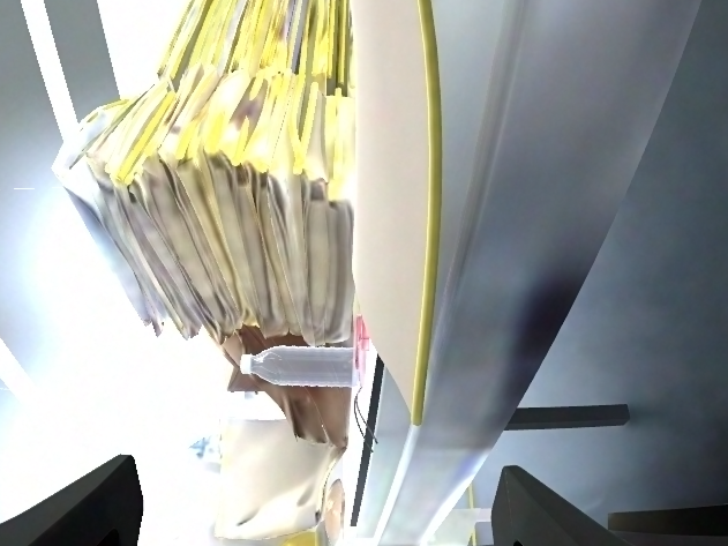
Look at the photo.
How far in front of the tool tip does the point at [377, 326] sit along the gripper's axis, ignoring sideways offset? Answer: Around 0.238 m
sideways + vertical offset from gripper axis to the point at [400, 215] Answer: 0.037 m to the right, 0.012 m down
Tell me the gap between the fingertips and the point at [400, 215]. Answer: Around 0.215 m
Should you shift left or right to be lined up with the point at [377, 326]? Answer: Right
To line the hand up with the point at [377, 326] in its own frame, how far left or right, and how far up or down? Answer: 0.029 m to the right, 0.091 m down
